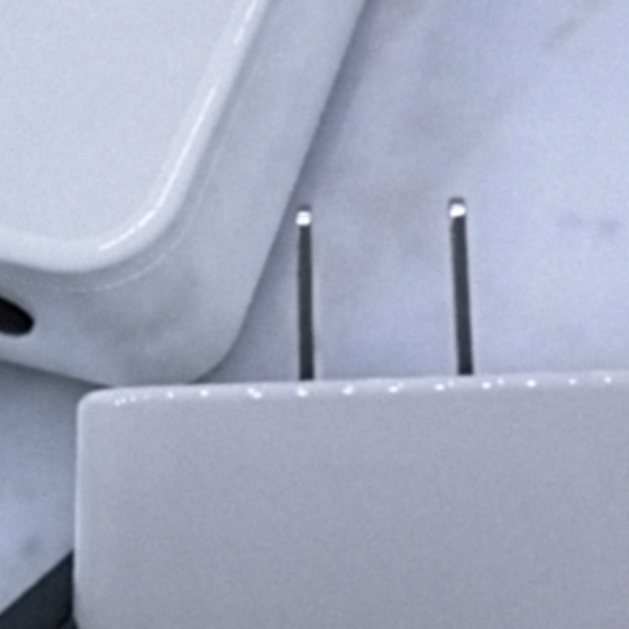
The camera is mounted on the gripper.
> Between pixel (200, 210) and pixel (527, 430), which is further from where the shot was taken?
pixel (200, 210)
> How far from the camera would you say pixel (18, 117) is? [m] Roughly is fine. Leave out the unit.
0.11
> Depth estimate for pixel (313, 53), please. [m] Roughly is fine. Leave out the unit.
0.13
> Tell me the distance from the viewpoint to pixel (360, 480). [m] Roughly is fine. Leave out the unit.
0.07
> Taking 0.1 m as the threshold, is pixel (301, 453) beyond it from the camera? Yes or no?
no
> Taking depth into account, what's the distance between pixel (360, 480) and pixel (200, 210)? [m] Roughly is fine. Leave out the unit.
0.04
